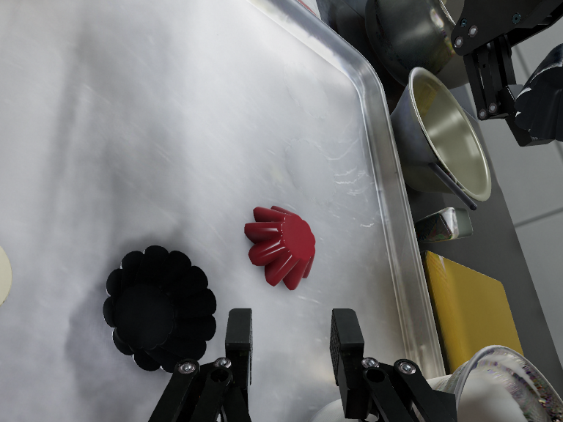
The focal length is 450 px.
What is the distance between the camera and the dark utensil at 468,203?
roughly 33.9 cm
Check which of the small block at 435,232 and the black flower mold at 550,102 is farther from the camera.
the small block
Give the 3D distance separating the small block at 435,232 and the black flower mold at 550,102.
roughly 27.8 cm
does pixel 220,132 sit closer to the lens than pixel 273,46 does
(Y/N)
Y
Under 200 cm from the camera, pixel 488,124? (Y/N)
Y
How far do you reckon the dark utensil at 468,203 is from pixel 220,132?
roughly 19.3 cm
